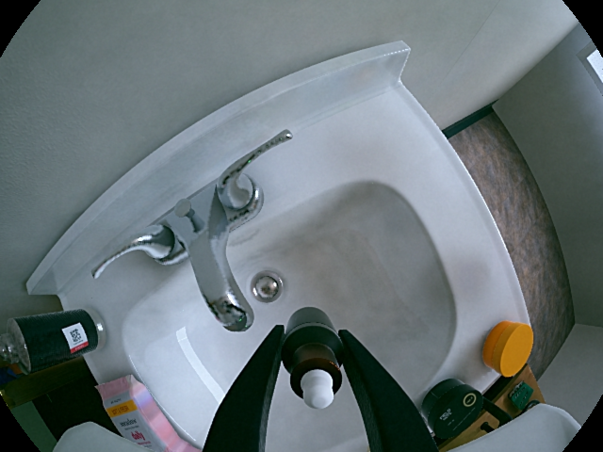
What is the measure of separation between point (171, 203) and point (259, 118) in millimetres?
141

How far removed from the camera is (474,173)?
1132 mm

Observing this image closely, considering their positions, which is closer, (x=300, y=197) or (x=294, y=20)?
(x=294, y=20)

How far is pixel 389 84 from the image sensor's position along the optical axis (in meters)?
0.27

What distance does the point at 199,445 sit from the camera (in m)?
0.21

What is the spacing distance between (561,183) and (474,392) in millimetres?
1825

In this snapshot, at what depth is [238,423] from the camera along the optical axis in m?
0.07

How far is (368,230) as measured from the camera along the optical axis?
315 mm

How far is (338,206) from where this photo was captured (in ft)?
1.00

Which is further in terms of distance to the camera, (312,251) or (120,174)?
(312,251)

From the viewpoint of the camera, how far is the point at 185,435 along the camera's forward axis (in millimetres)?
208

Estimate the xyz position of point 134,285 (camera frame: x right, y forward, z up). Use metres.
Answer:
(-0.207, 0.237, -0.074)

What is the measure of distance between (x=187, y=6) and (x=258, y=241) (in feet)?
0.89

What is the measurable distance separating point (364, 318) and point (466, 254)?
0.18m

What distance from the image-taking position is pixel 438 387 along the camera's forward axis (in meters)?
0.21

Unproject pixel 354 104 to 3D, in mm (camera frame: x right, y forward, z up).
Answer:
(68, 270, 154)

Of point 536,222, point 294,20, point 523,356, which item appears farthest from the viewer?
point 536,222
